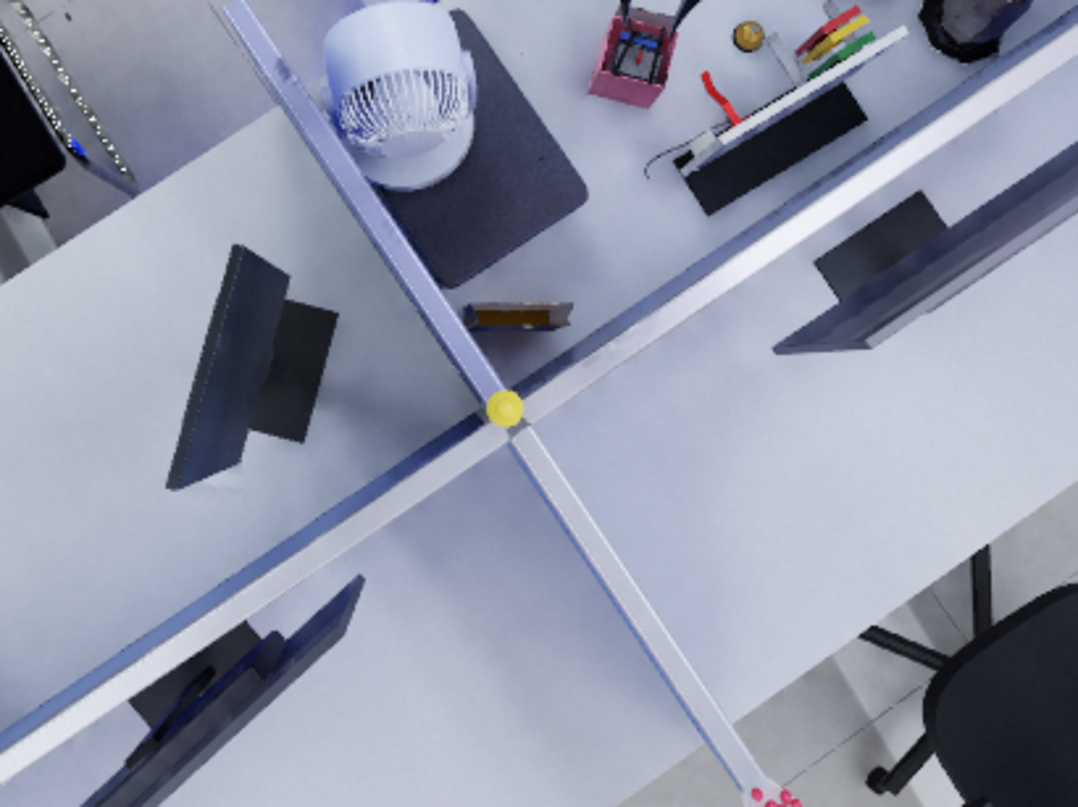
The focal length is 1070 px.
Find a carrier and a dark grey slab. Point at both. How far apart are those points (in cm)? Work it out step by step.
Carrier: at (608, 82), depth ≈ 170.5 cm
Dark grey slab: at (514, 190), depth ≈ 168.3 cm
Gap in the image plane ≈ 23.1 cm
Depth gap = 170.5 - 168.3 = 2.2 cm
Total distance = sqrt(gap in the image plane^2 + depth gap^2) = sqrt(23.1^2 + 2.2^2) = 23.2 cm
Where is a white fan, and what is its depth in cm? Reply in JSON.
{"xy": [414, 101], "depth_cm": 150.3}
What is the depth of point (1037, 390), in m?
1.75
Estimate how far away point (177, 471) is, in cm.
113.0
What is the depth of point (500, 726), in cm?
169.8
